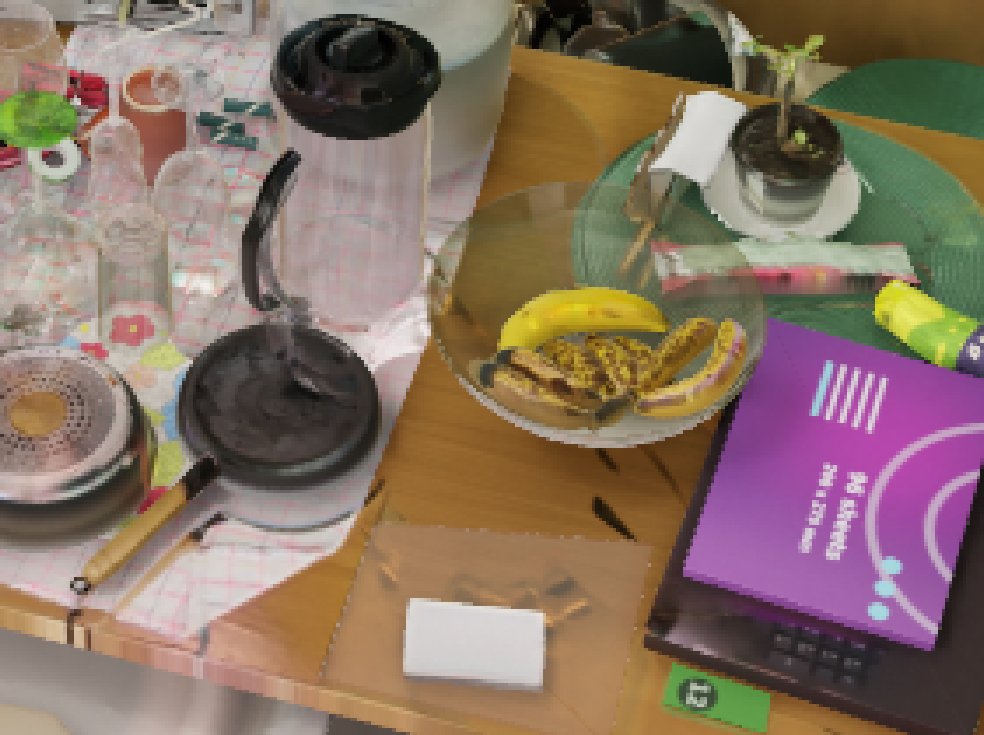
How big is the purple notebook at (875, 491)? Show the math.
Real size ≈ 20.6 cm
Edge pixels: (724, 448), (966, 517)
Size in the image = √((966 - 724)² + (517 - 448)²) = 252 px
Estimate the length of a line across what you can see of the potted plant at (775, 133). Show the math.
Real size ≈ 9.7 cm
Edge pixels: (732, 138), (836, 127)
Size in the image = √((836 - 732)² + (138 - 127)²) = 105 px
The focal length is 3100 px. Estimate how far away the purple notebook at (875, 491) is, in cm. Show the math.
Depth = focal length · real size / size in the image = 3100 · 20.6 / 252 = 253.4 cm
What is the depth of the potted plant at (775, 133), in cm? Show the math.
Depth = focal length · real size / size in the image = 3100 · 9.7 / 105 = 286.4 cm
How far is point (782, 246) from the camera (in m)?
2.793
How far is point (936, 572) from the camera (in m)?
2.538
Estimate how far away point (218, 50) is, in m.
3.045
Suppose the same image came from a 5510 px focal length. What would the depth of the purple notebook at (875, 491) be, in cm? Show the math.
Depth = focal length · real size / size in the image = 5510 · 20.6 / 252 = 450.4 cm
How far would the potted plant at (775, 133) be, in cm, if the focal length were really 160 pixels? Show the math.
Depth = focal length · real size / size in the image = 160 · 9.7 / 105 = 14.8 cm
